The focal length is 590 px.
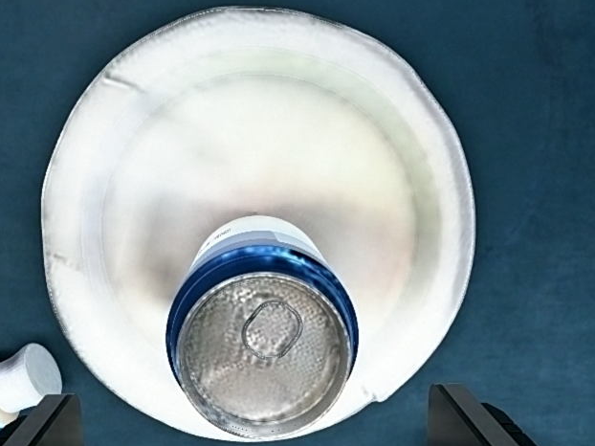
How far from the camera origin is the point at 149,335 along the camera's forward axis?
0.943 feet

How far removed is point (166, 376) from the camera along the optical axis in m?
0.281

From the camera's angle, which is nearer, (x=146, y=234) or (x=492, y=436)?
(x=492, y=436)

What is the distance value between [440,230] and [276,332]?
0.423ft

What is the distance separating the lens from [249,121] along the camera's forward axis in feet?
0.917

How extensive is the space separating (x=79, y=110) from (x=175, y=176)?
0.169ft

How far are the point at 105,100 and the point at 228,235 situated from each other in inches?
3.47

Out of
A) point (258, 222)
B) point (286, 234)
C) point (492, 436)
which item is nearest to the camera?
point (492, 436)

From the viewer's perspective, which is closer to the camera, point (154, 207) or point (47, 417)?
point (47, 417)

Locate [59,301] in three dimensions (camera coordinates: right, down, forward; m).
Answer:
(-0.113, 0.037, 0.270)

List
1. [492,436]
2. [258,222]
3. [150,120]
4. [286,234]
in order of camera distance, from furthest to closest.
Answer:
[150,120] → [258,222] → [286,234] → [492,436]

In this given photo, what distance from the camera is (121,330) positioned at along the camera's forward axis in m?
0.279

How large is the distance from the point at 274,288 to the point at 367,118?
0.130 meters

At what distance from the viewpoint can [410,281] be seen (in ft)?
0.963

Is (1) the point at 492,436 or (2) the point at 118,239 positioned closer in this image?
(1) the point at 492,436

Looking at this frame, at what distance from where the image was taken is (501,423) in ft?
0.418

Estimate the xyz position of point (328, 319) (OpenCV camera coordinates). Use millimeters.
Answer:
(10, 30, 183)

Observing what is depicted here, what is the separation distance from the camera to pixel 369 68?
264 mm

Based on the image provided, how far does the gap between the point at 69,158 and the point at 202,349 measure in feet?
0.427

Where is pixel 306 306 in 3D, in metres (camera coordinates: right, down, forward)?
(0.003, 0.026, 0.182)

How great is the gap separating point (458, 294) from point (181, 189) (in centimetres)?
14.3

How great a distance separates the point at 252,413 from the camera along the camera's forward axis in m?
0.185

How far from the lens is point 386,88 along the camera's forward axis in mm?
267
